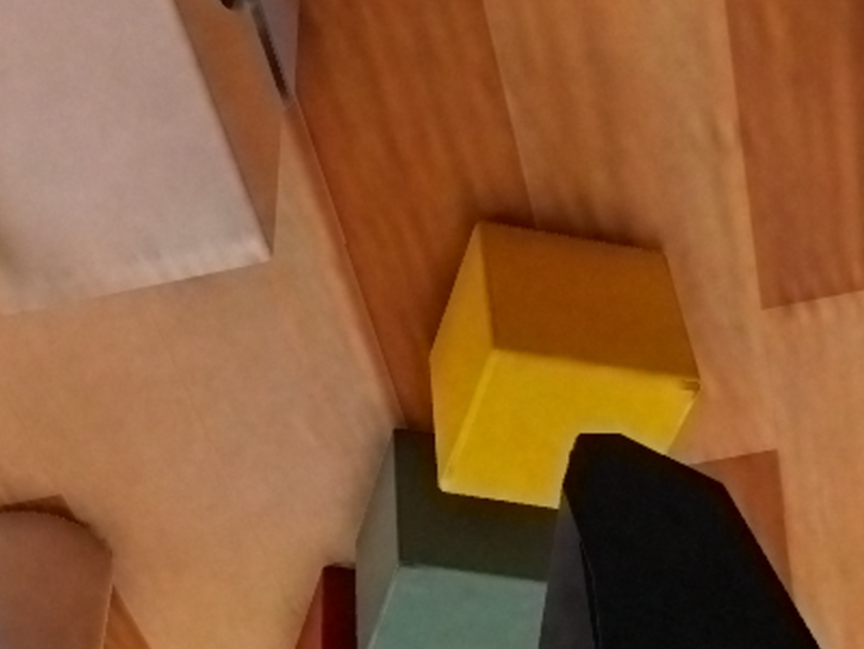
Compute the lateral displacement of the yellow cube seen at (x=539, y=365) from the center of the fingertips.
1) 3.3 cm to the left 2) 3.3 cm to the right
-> 2)
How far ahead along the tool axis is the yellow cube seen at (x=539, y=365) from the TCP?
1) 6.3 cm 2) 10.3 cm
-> 1)
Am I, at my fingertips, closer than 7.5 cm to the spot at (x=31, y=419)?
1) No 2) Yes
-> 1)
